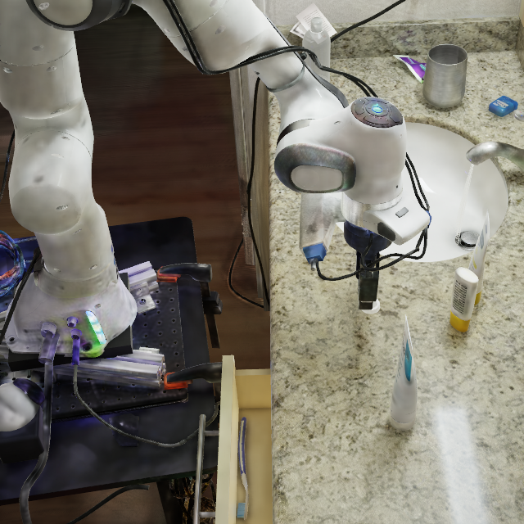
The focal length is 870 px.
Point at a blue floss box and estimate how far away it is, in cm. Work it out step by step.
Position in the image: (502, 110)
Edge pixels: (492, 112), (513, 99)
Apparent span = √((513 - 492)² + (112 - 99)²) = 25 px
Actual span ≈ 5.2 cm
Distance = focal length · actual span / apparent span = 870 · 5.2 / 25 = 181.0 cm
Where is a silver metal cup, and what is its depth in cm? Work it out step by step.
Position in the image: (435, 88)
Edge pixels: (441, 107), (448, 44)
Apparent span = √((448 - 441)² + (107 - 44)²) = 63 px
Actual span ≈ 12.8 cm
Distance = focal length · actual span / apparent span = 870 · 12.8 / 63 = 176.8 cm
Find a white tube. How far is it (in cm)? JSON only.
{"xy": [464, 286], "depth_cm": 130.7}
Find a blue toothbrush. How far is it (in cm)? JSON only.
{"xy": [241, 512], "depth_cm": 133.8}
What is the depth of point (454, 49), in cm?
177.8
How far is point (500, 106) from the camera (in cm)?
176.9
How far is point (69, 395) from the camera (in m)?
1.456
